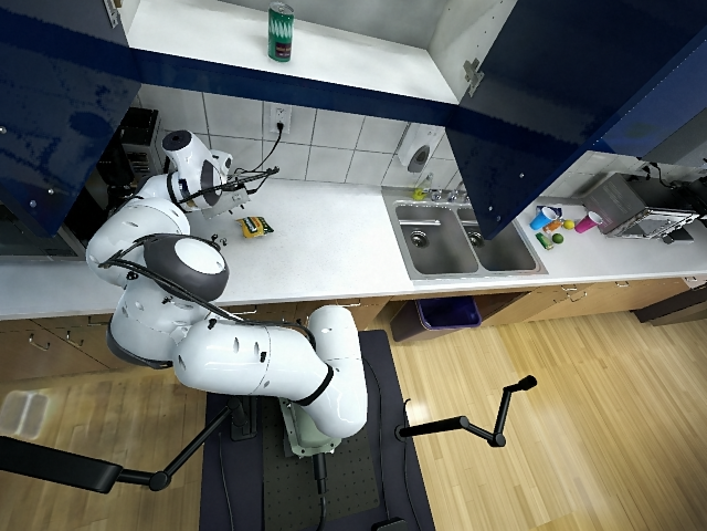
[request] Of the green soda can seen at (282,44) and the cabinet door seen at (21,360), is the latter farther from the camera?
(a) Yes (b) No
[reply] a
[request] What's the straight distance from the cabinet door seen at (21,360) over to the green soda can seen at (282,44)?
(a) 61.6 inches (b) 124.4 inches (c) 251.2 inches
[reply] a
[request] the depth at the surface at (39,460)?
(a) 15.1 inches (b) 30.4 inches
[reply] a
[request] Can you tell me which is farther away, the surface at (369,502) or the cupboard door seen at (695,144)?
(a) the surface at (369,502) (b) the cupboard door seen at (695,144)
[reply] b
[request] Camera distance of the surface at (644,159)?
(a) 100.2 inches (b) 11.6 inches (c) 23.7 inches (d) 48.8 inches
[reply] d
